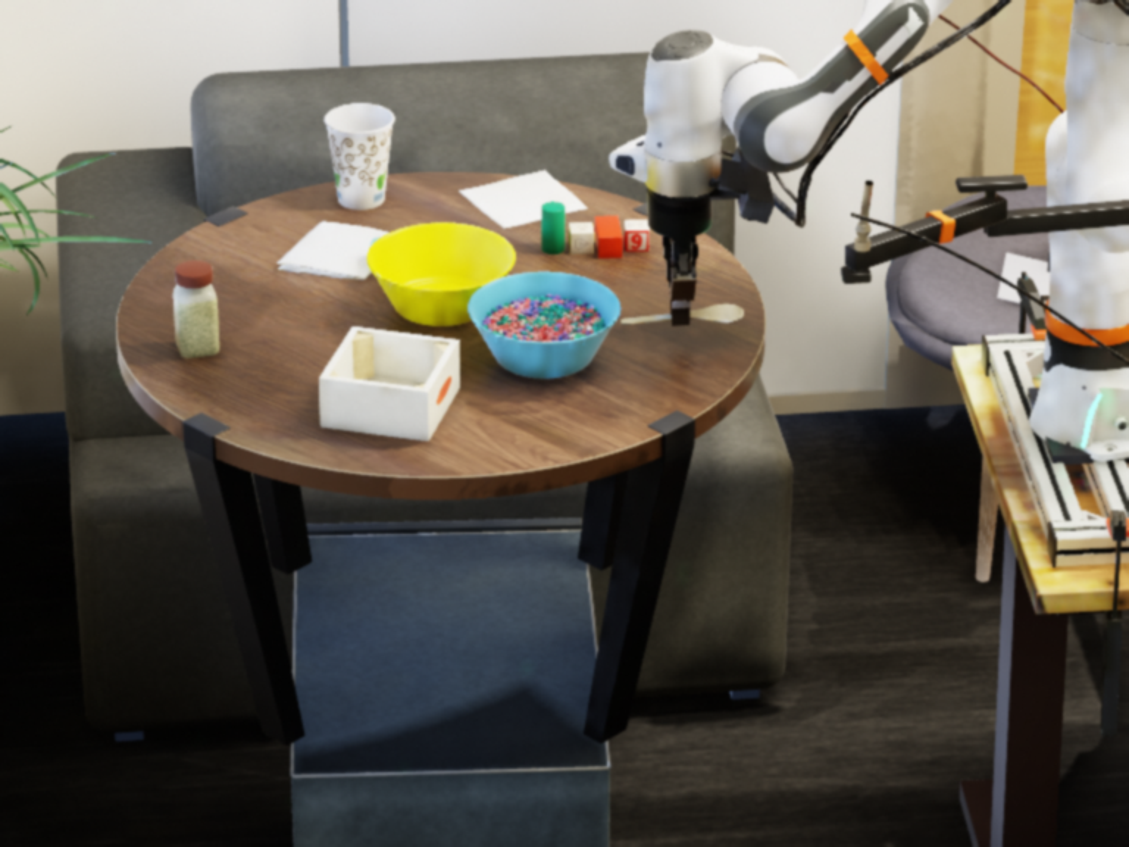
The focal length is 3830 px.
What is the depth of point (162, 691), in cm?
537.7
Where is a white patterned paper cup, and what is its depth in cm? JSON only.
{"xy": [357, 166], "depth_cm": 476.8}
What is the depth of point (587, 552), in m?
4.962
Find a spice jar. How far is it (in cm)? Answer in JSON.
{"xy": [190, 313], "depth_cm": 443.5}
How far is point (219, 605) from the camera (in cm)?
531.9
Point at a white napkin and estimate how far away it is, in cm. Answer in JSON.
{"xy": [327, 259], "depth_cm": 466.3}
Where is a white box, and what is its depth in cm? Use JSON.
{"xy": [384, 383], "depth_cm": 428.6}
